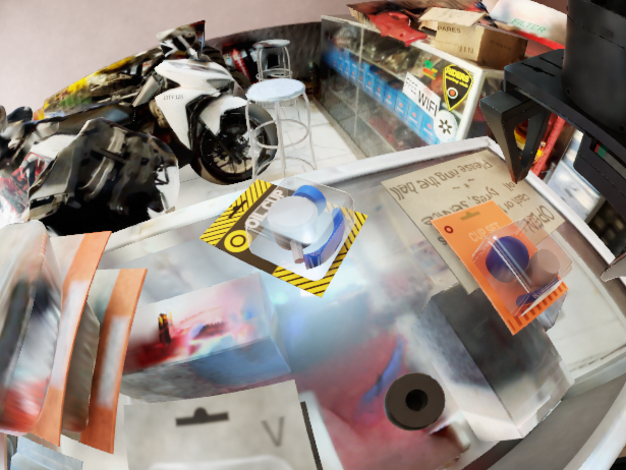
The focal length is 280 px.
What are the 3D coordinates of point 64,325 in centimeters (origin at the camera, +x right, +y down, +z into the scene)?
(-15.3, 5.5, 11.9)

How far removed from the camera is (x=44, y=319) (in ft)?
0.308

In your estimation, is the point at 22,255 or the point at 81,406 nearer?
the point at 22,255

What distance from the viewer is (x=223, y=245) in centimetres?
22.2

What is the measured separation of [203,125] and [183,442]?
172.9cm

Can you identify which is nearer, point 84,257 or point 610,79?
point 610,79

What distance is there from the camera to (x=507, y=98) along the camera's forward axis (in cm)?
12.1

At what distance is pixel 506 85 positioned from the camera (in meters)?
0.100

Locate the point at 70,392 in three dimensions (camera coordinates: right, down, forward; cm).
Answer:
(-15.2, 9.7, 10.9)

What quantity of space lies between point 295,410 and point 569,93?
0.577 ft

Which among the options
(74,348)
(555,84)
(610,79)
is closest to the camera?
(610,79)

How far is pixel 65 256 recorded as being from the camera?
154 mm

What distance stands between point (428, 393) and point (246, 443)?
9.9 centimetres

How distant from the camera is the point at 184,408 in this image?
0.329 feet

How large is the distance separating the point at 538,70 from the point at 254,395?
7.95 inches

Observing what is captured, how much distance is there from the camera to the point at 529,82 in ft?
0.277

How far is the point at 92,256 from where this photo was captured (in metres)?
0.155
